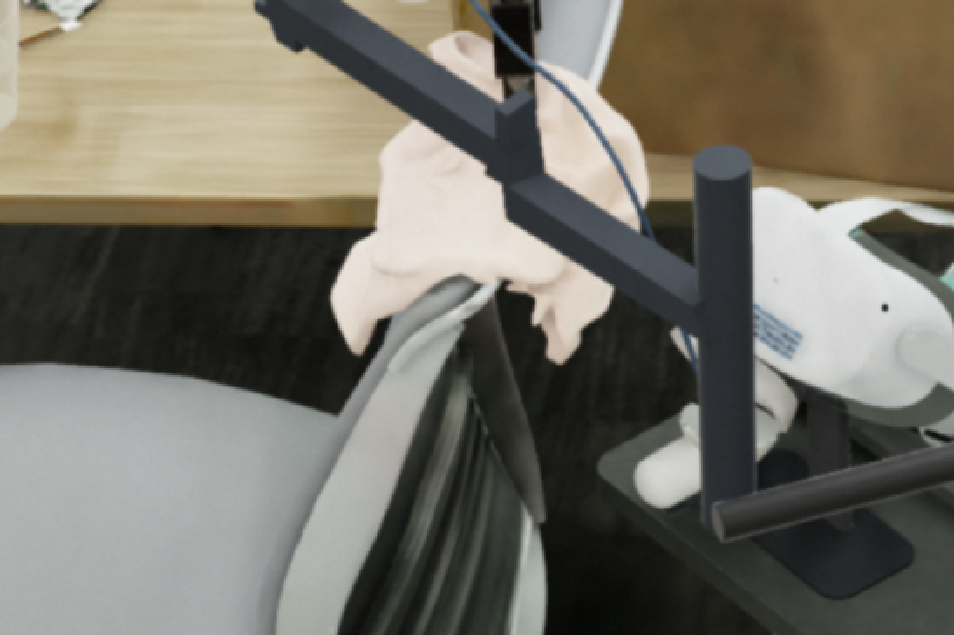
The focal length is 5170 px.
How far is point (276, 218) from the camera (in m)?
4.02
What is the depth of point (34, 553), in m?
3.94
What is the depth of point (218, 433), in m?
4.04
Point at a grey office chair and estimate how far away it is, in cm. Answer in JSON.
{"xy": [215, 602], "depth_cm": 391.9}
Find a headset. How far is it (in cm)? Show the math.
Position in the image: (806, 330)
Edges: (868, 421), (891, 200)
Span in pixels = √((891 - 868)² + (421 - 200)²) = 222 px
Actual span ≈ 15.0 cm
Distance from the camera = focal length × actual span / span in pixels = 5170 × 15.0 / 222 = 349.3 cm
